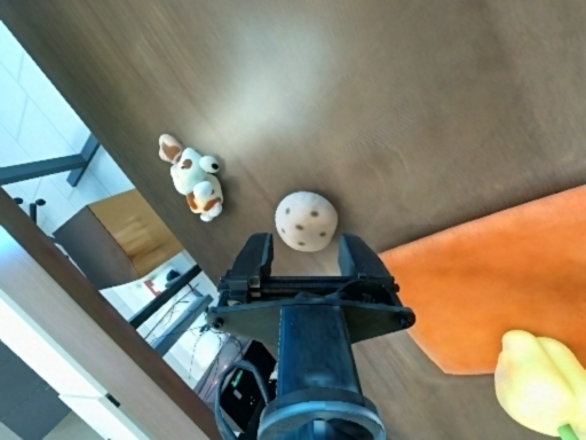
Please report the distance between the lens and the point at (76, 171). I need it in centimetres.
150.7
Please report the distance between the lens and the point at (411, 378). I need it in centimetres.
26.0
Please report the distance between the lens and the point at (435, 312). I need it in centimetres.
20.1
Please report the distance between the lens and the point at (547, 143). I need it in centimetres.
13.7
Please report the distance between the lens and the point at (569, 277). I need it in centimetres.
14.8
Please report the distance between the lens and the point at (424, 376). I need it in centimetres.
25.2
